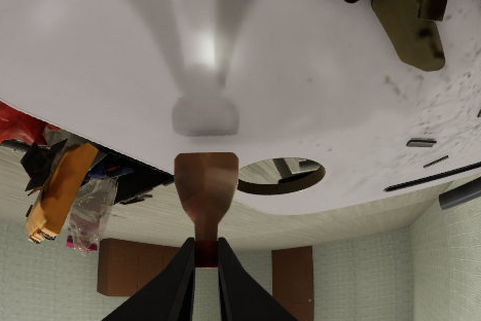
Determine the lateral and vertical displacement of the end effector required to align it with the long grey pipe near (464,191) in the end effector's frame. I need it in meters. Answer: Right: 0.359 meters, then down: 0.012 meters
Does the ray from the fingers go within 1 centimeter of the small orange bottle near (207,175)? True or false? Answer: False
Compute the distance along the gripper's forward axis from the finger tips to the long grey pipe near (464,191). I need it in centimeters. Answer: 7.5 centimeters
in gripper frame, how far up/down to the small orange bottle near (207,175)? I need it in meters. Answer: Up: 0.029 meters
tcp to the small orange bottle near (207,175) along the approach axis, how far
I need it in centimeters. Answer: 1.9 centimeters
